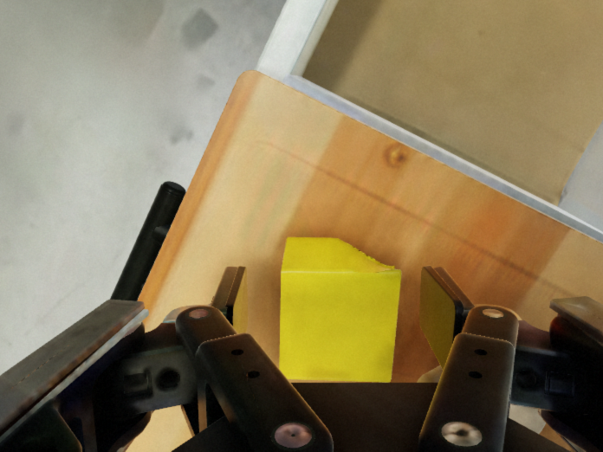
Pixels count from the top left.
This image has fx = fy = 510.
- Find the distance between the point at (x=547, y=189) and the camera. (in cm) Use a full sentence.
- The point at (x=547, y=189) has a depth from the camera of 27.0 centimetres.
- what's the side-to-side gap from the fingers to the point at (x=410, y=68)
(in cm) Use a full sentence.
- I need to move sideways to line up with the point at (x=410, y=68), and the move is 4.3 centimetres to the right.
- the move, not forward, that aims the claw at the point at (x=547, y=189), in cm? Use a full sentence.
- To center the point at (x=547, y=189) on the tool axis, the gripper moves 11.9 centimetres to the right and 1.6 centimetres up.
- Fingertips to the point at (x=179, y=186), what's the distance, in cm? Reply in plain English.
- Straight-line range from the fingertips to the point at (x=179, y=186): 10.9 centimetres.
